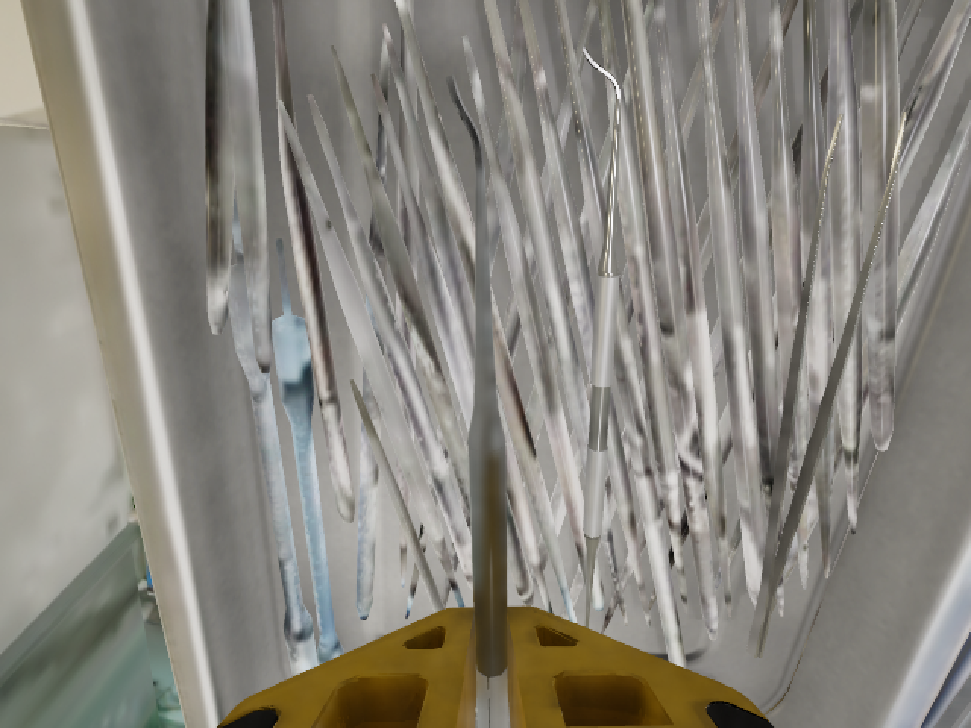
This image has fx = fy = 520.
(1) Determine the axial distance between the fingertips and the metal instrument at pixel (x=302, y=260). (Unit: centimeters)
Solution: 6.0 centimeters.
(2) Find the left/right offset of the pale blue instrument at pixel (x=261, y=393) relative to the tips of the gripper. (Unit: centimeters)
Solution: 6.0 centimeters left.
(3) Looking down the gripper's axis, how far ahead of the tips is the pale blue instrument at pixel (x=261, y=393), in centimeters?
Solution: 6.0 centimeters.
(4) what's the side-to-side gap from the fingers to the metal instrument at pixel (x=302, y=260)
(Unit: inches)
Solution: 1.8 inches left.
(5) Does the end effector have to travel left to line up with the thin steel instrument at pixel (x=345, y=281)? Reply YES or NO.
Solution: YES.
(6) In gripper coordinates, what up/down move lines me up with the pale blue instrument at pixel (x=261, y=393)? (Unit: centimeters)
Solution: 1.8 centimeters up.
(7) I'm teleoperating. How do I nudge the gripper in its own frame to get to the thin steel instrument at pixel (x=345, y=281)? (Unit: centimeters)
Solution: 3.4 centimeters left, then 4.9 centimeters up, then 5.6 centimeters forward.
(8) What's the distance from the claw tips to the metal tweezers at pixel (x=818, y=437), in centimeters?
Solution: 9.8 centimeters.
